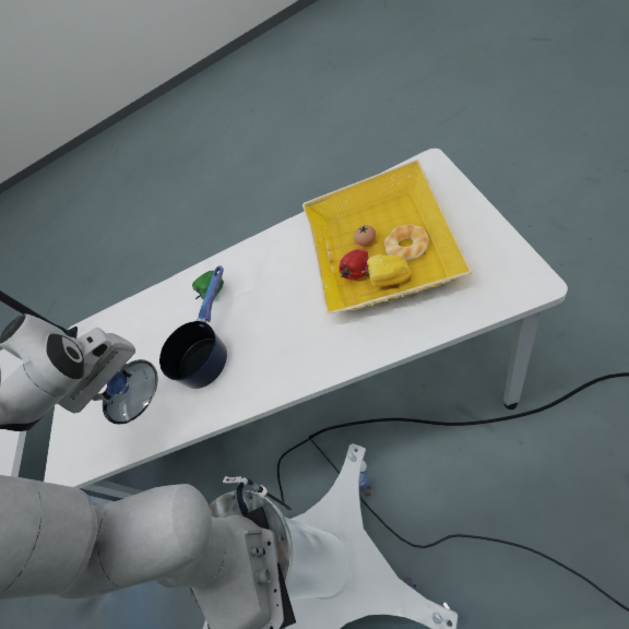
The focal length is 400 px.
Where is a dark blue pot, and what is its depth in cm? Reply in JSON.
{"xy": [199, 363], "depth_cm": 111.4}
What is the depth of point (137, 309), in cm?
135.8
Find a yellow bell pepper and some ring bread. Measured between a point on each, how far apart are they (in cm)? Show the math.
Yellow bell pepper: pixel (383, 266), depth ≈ 93.3 cm
Ring bread: pixel (414, 252), depth ≈ 98.1 cm
Difference in the image plane ≈ 9.9 cm
Depth difference = 98.1 - 93.3 = 4.8 cm
Distance = √(difference in the image plane² + depth difference²) = √(9.9² + 4.8²) = 11.0 cm
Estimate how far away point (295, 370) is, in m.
0.98
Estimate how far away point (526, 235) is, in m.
1.73
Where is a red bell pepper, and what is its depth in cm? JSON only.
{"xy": [356, 265], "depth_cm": 98.3}
